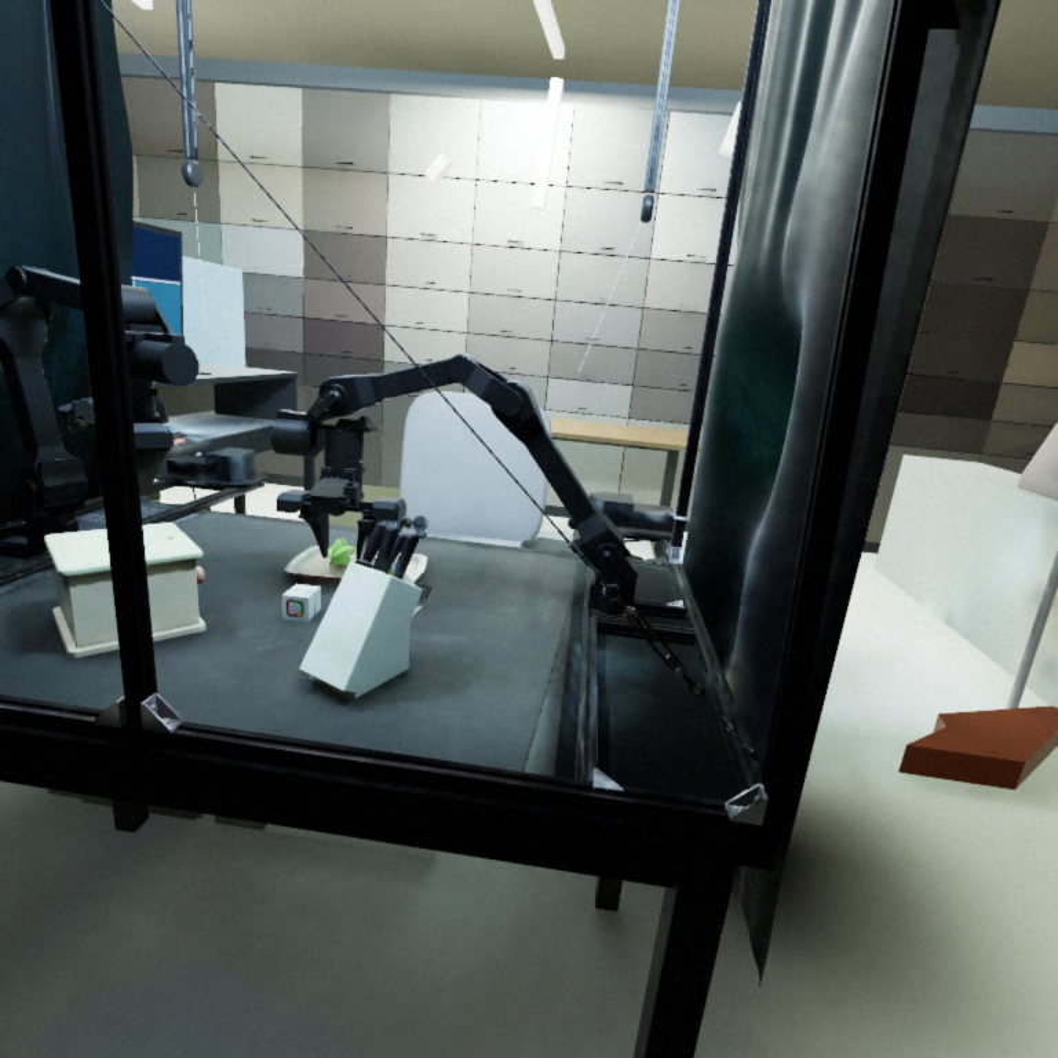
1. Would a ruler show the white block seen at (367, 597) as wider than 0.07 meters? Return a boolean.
True
